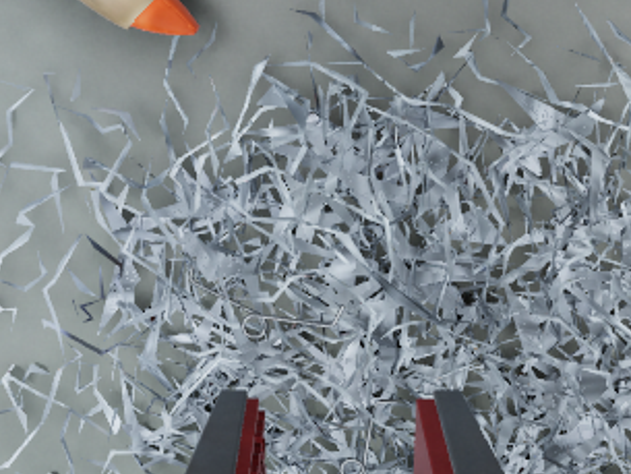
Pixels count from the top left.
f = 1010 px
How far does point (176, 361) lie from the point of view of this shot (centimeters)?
22 centimeters
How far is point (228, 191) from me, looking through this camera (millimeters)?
204 millimeters
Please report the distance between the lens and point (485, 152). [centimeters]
20 centimeters
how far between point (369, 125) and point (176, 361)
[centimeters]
7 centimeters
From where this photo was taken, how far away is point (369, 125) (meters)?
0.20 meters
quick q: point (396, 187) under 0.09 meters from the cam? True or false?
false
